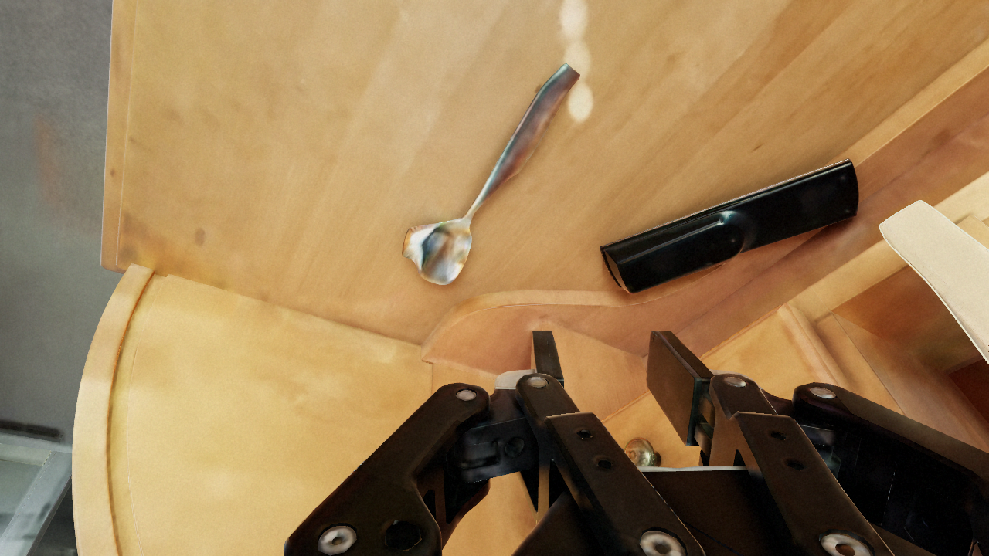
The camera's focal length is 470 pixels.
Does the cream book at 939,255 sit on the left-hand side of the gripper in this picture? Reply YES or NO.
NO.
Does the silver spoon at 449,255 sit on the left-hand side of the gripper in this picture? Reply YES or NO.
YES.
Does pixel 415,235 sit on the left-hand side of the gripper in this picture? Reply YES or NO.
YES.
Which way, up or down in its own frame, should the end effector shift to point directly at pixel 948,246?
Up.
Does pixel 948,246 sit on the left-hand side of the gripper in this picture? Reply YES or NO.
NO.
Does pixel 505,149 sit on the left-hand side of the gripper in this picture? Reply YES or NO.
YES.
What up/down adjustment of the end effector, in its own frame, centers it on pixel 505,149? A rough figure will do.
Up: 7 cm.
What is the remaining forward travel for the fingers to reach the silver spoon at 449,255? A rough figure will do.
24 cm.
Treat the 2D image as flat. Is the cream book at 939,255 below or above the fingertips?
Above.
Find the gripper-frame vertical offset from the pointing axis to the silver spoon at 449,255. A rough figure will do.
Down: 2 cm.
